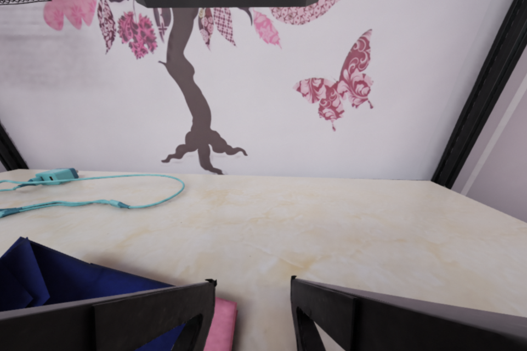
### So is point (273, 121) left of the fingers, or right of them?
right

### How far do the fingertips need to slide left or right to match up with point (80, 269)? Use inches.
left 4.8 inches

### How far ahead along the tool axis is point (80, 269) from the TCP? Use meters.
0.038 meters

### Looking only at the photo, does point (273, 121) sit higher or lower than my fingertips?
higher

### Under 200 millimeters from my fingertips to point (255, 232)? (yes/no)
yes

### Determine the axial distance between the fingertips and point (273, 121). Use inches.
12.9 inches

